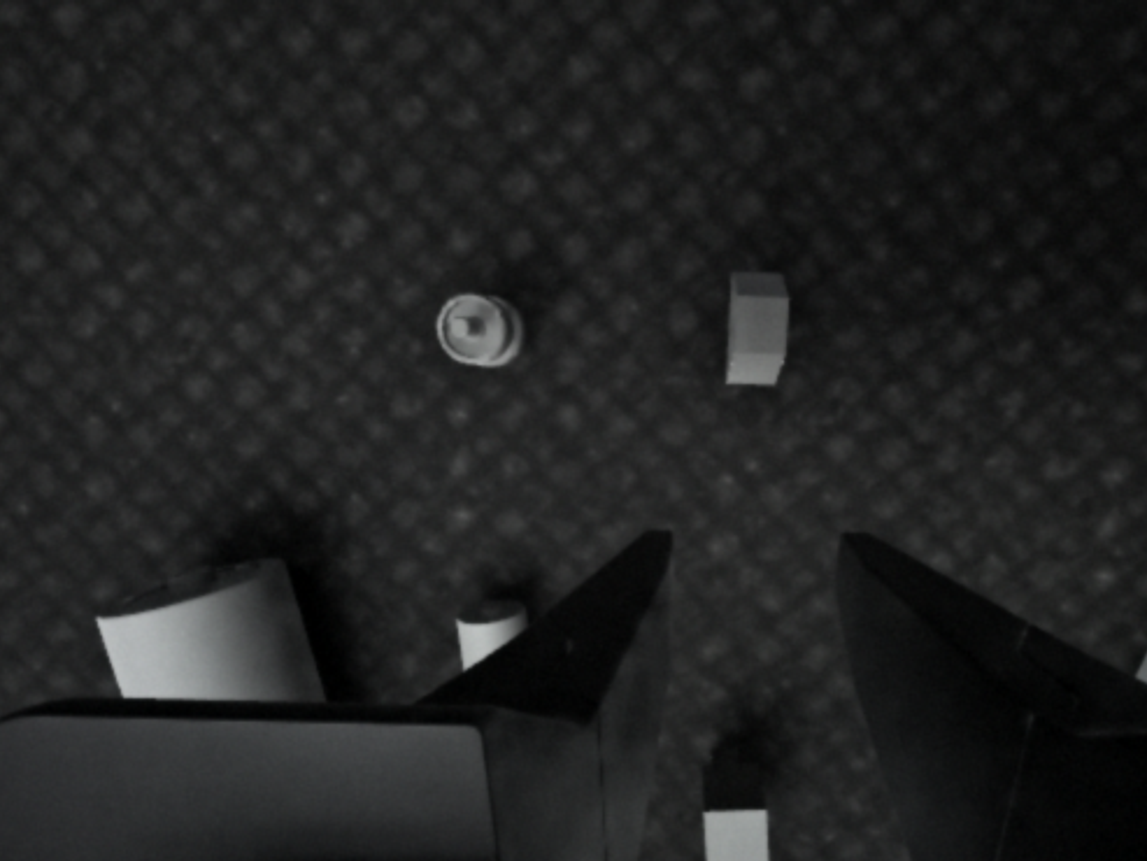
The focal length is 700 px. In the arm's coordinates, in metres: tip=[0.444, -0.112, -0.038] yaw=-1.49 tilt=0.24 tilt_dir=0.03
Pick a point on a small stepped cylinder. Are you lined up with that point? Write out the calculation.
Small stepped cylinder: at (487, 333)
Spot straight below the gripper: (734, 504)
Offset right in the image ≈ -0.049 m
Offset up in the image ≈ 0.037 m
Image right, in the arm's axes = (cos(yaw), sin(yaw)) = (cos(-1.49), sin(-1.49)) = (0.081, -0.997)
Image up, in the arm's axes = (-sin(yaw), cos(yaw)) = (0.997, 0.081)
Move = offset right × image right + offset up × image up = -0.049 × (0.081, -0.997) + 0.037 × (0.997, 0.081) = (0.033, 0.052) m
Target = tip + move = (0.444, -0.112) + (0.033, 0.052) = (0.477, -0.060) m
Length of the move = √(0.033² + 0.052²) = 0.062 m
Lined up (within 0.02 m)? 0.062 ≥ 0.02, so no
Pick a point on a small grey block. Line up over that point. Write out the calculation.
Small grey block: at (761, 331)
Spot straight below the gripper: (734, 504)
Offset right in the image ≈ 0.003 m
Offset up in the image ≈ 0.037 m
Image right, in the arm's axes = (cos(yaw), sin(yaw)) = (cos(-1.49), sin(-1.49)) = (0.081, -0.997)
Image up, in the arm's axes = (-sin(yaw), cos(yaw)) = (0.997, 0.081)
Move = offset right × image right + offset up × image up = 0.003 × (0.081, -0.997) + 0.037 × (0.997, 0.081) = (0.037, 0.000) m
Target = tip + move = (0.444, -0.112) + (0.037, 0.000) = (0.481, -0.112) m
Length of the move = √(0.037² + 0.000²) = 0.037 m
Lined up to begin with (within 0.02 m)? 0.037 ≥ 0.02, so no
